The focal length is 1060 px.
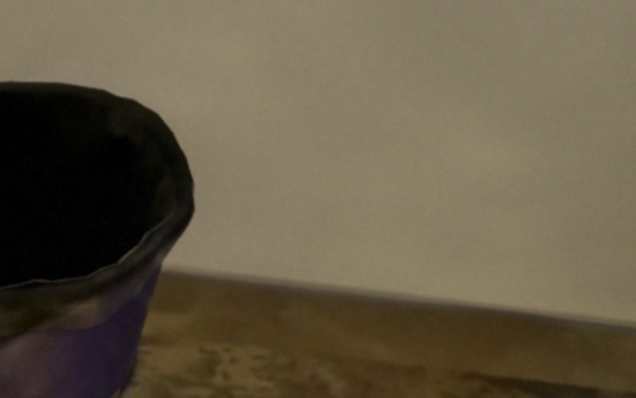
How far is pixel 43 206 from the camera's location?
1217mm

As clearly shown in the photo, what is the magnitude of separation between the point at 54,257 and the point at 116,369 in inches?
7.24

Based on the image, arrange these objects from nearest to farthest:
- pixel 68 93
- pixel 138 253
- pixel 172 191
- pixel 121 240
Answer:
pixel 138 253 < pixel 172 191 < pixel 68 93 < pixel 121 240

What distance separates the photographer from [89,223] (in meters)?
1.227

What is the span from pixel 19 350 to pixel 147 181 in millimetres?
222

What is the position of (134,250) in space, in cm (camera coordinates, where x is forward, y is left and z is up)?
(98.6, 17.1, -4.8)

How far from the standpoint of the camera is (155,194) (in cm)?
111.4

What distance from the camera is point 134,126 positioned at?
1.122 metres

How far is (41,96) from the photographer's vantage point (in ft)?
3.698

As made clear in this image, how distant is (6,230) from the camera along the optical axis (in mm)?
1215

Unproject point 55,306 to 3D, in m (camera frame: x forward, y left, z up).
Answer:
(0.954, 0.236, -0.097)

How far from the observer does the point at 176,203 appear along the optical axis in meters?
1.037

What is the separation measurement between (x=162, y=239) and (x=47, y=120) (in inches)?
9.43

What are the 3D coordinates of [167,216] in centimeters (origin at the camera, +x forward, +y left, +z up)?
(106.4, 15.2, -1.8)

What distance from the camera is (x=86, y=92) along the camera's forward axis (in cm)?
113.0

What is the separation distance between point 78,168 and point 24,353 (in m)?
0.238

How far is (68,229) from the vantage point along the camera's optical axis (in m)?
1.238

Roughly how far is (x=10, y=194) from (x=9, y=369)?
0.227 meters

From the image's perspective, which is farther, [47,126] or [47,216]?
[47,216]

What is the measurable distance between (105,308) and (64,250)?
0.289 m

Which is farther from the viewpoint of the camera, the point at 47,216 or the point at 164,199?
the point at 47,216

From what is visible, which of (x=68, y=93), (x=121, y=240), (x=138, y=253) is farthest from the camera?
(x=121, y=240)

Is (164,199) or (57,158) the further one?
(57,158)
